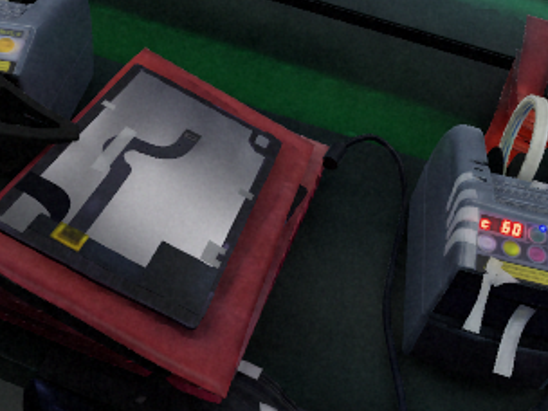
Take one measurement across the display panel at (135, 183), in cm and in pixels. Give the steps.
Actual size ≈ 14.8 cm
Endpoints: (61, 143), (237, 238)
Size in the image = sqrt((237 - 61)^2 + (238 - 143)^2) = 200 px
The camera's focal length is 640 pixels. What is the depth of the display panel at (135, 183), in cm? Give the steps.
Distance from the camera = focal length * actual size / size in the image = 640 * 14.8 / 200 = 47.4 cm
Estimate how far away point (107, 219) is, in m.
0.442
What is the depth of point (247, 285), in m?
0.461
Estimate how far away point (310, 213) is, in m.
0.617
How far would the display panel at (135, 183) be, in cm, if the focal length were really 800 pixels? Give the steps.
Distance from the camera = focal length * actual size / size in the image = 800 * 14.8 / 200 = 59.2 cm
